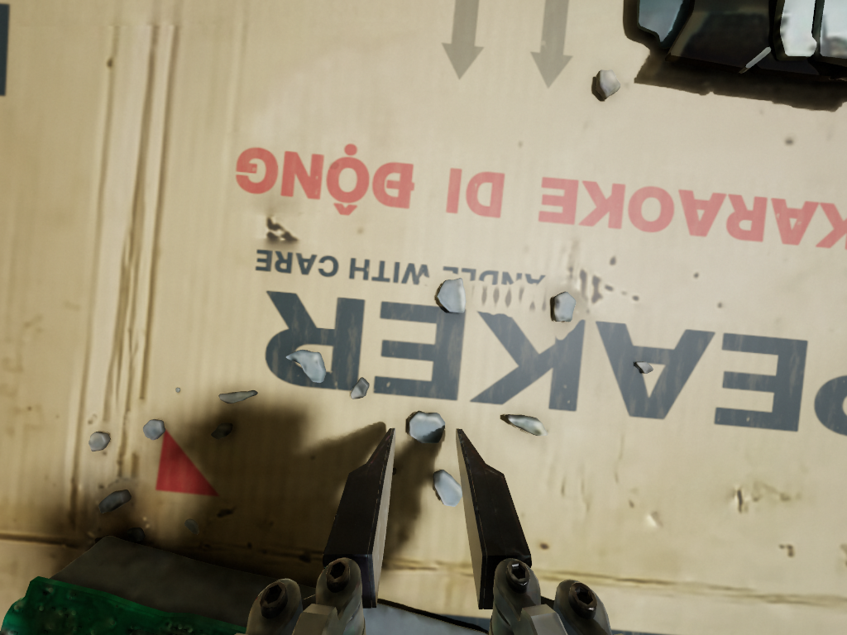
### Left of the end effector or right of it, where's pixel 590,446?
Right

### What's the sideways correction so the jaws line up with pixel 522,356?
Right by 4.9 centimetres

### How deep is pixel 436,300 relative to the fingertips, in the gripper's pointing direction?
2.8 centimetres

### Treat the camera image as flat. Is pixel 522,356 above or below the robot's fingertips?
Above

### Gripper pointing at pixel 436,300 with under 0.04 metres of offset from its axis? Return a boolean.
False

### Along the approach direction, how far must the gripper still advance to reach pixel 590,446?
0.9 centimetres

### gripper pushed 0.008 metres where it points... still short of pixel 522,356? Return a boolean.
True

